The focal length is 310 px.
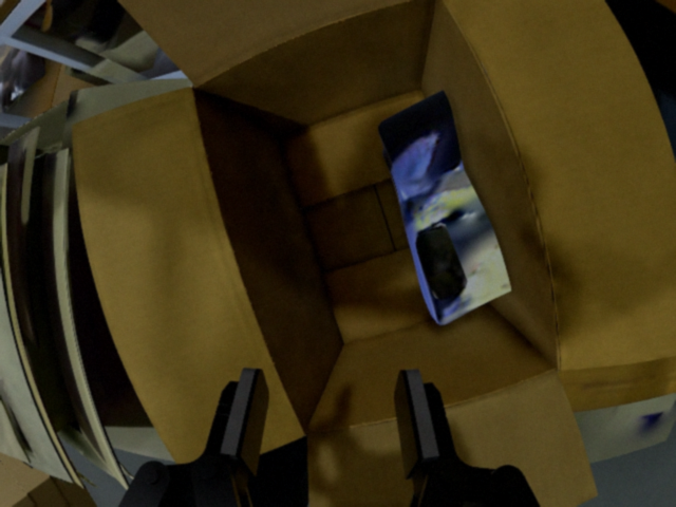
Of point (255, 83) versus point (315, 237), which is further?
point (315, 237)

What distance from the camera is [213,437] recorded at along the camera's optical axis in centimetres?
8.2

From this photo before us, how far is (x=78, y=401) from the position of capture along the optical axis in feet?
0.96

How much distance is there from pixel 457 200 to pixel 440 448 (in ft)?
0.87

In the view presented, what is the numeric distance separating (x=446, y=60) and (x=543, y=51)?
0.346 ft

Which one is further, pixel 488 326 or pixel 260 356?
pixel 488 326

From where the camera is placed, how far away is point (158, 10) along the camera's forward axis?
0.14m

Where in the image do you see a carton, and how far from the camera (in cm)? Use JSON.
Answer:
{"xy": [87, 437], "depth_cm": 32.3}

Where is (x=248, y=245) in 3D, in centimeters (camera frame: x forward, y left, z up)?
(24.5, 7.3, 0.6)

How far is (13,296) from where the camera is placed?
0.641 feet

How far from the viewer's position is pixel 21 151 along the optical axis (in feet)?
0.75

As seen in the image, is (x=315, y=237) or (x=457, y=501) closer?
(x=457, y=501)

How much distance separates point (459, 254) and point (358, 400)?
170 millimetres

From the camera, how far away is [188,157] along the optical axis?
208mm

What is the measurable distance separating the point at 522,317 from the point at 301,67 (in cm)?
31.3

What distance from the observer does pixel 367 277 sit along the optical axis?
0.41m

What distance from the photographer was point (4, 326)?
0.641 ft

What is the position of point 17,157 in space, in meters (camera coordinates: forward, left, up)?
(0.232, 0.423, 0.126)
